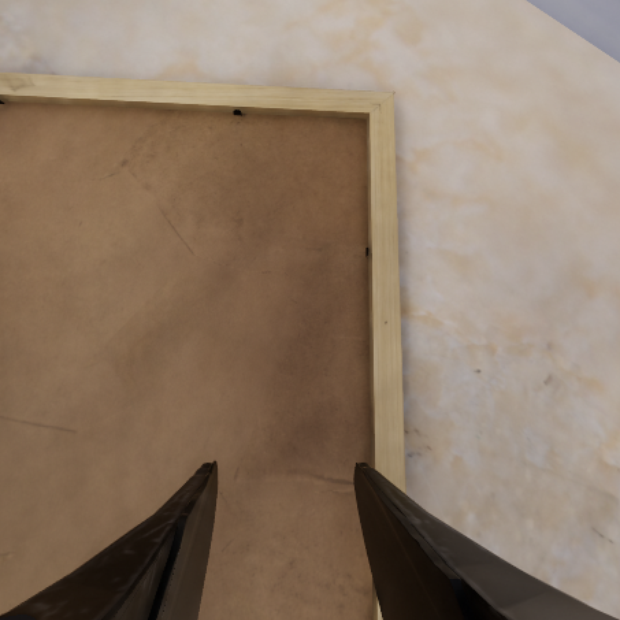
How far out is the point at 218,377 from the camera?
0.171 m

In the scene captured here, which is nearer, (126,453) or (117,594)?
(117,594)

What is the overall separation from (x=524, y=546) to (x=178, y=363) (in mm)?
209

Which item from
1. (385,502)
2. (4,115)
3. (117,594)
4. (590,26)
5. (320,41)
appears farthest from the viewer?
(590,26)

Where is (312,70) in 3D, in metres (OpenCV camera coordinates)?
(0.000, -0.168, 0.193)

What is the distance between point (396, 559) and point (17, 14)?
1.163ft

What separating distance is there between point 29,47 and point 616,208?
40.6cm

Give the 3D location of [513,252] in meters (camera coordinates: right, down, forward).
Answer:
(0.125, -0.041, 0.207)

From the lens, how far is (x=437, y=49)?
8.07 inches

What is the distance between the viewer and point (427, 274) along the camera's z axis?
0.655 feet

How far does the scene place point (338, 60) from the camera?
195 millimetres

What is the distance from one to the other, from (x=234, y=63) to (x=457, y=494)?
29.7 cm

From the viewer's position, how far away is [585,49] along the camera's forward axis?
220mm

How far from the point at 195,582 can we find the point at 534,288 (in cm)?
22.1

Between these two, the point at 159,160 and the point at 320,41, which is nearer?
the point at 159,160

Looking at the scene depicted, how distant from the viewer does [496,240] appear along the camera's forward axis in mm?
206

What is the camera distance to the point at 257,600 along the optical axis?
0.173 meters

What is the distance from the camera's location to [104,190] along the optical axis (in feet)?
0.536

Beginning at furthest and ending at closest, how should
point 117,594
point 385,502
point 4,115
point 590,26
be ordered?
1. point 590,26
2. point 4,115
3. point 385,502
4. point 117,594

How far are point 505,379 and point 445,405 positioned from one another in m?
0.039

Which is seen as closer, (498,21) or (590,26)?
(498,21)

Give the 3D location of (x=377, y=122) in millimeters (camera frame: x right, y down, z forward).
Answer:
(39, -117, 179)

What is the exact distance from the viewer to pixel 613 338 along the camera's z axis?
0.214 m
